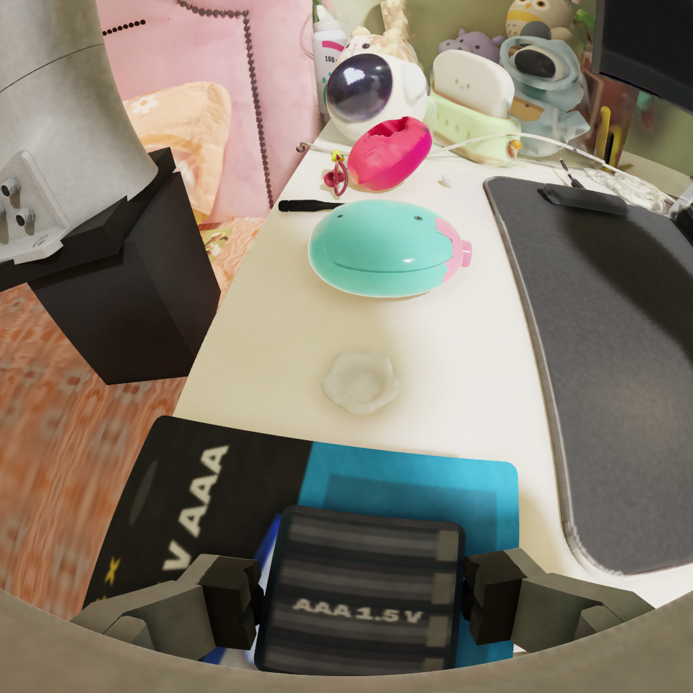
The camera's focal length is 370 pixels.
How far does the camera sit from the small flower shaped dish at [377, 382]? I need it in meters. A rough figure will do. 0.14 m
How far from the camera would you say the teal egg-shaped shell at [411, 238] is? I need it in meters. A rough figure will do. 0.16 m
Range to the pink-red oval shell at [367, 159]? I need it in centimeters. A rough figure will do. 24 cm
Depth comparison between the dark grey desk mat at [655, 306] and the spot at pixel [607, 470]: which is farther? the dark grey desk mat at [655, 306]
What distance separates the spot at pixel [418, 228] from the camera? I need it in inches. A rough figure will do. 7 in
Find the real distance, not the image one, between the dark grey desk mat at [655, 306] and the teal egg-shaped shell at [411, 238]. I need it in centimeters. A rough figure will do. 17 cm
